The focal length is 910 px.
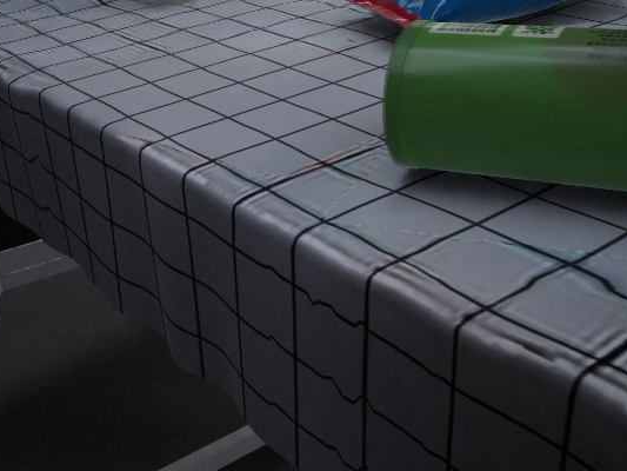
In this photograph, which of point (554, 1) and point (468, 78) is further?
point (554, 1)

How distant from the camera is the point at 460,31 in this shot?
0.389 metres

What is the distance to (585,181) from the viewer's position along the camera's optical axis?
376 mm

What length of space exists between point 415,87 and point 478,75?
2.7 cm

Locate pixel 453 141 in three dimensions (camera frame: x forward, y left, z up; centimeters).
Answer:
(38.5, -5.9, 4.0)

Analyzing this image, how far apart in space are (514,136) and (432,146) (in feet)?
0.122

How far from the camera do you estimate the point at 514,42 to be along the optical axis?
375 millimetres

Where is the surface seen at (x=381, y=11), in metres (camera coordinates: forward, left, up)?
(0.608, -0.046, 0.149)

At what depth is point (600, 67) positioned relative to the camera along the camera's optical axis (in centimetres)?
35.5

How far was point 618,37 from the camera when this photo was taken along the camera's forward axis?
1.191 feet

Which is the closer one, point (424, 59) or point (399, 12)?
point (424, 59)

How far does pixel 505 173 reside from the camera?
0.392 metres

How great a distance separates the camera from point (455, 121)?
38.0cm

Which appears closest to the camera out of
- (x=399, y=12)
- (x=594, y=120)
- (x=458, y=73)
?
(x=594, y=120)

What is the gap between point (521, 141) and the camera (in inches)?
14.61

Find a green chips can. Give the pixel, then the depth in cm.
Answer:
(526, 88), 36.5 cm

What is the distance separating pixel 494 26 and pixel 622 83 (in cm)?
6.5
